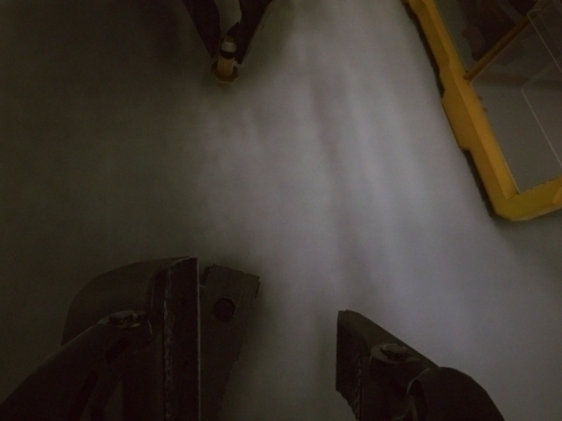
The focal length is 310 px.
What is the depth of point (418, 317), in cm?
20.5
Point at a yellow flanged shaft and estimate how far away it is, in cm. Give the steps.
Pixel: (225, 68)
Edge pixels: (224, 36), (224, 83)
Size in the image = 83 - 36 = 47 px
True size ~ 3.1 cm
Depth = focal length * true size / size in the image = 310 * 3.1 / 47 = 20.4 cm
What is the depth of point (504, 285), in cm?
23.4
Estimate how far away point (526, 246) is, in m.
0.255
